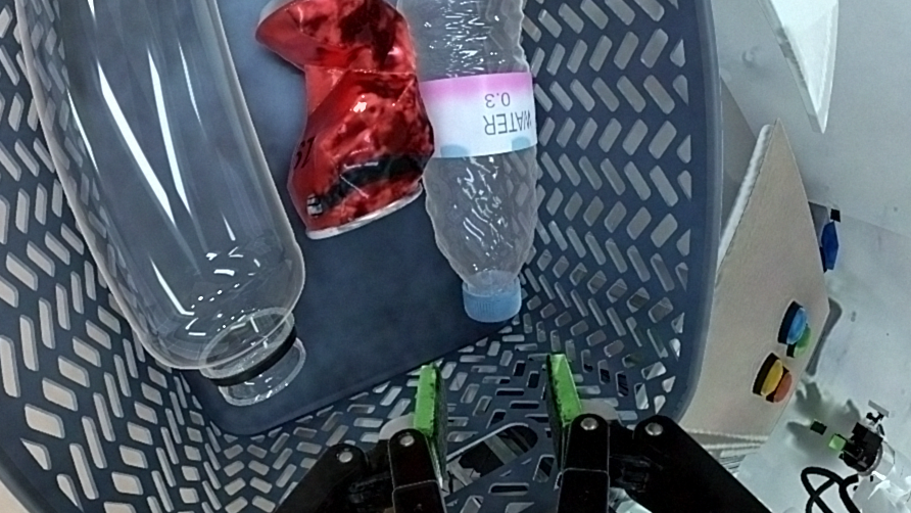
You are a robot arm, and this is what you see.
Question: Side offset from my fingertips to the plastic bottle seen at x=475, y=229?
Answer: 0.9 centimeters left

Question: Along the gripper frame's vertical axis, how far is the crushed red can seen at x=377, y=156 from where the gripper points?
Answer: 8.5 centimeters up

Question: Identify the one nearer the gripper fingertips: the spot at x=304, y=35 or the blue-grey basket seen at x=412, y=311.
Answer: The blue-grey basket

